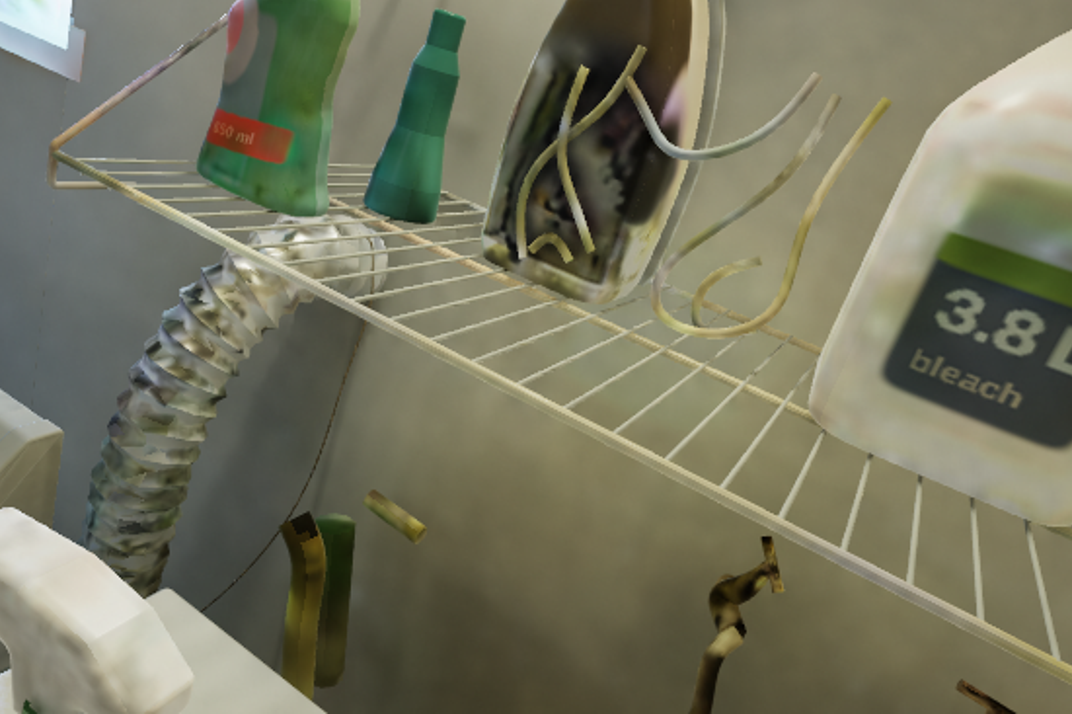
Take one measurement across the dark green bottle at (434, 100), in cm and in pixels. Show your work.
True size ≈ 15.2 cm
Opposite edges: (395, 220), (463, 15)
Size in pixels = √((463 − 395)² + (220 − 15)²) = 216 px
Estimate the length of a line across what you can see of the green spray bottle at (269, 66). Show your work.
True size ≈ 7.8 cm
Opposite edges: (224, 59), (338, 77)
Size in pixels = √((338 − 224)² + (77 − 59)²) = 115 px
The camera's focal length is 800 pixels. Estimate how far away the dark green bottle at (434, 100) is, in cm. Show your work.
Distance = focal length × true size / size in pixels = 800 × 15.2 / 216 = 56.3 cm
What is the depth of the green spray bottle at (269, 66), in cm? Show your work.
Distance = focal length × true size / size in pixels = 800 × 7.8 / 115 = 54.3 cm
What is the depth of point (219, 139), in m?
0.530
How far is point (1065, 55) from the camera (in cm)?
38.1
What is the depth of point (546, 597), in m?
0.775
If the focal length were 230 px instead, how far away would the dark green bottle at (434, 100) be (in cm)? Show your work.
Distance = focal length × true size / size in pixels = 230 × 15.2 / 216 = 16.2 cm
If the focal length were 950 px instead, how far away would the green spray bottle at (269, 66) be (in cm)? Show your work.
Distance = focal length × true size / size in pixels = 950 × 7.8 / 115 = 64.4 cm
